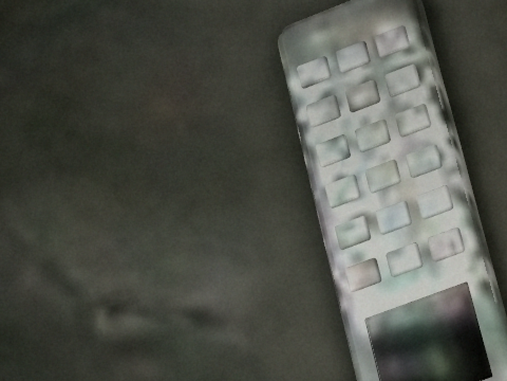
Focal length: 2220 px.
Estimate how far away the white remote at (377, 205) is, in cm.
66.9
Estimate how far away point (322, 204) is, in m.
0.656
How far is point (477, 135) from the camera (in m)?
0.656
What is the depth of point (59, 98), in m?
0.697
